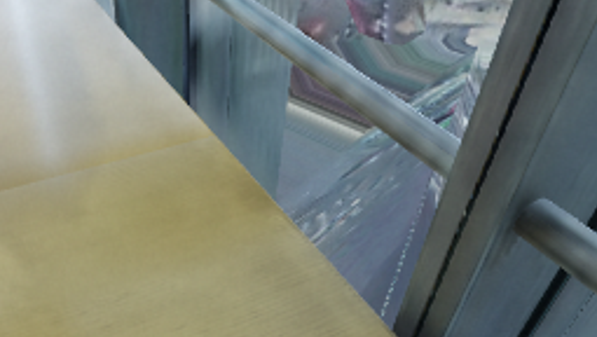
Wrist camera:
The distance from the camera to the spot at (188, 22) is 55 inches.
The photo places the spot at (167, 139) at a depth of 34 inches.
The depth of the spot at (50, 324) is 22 inches.
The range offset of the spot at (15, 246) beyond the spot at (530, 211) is 5 inches.
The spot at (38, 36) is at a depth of 43 inches.
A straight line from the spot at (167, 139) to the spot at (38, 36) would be 18 inches long.
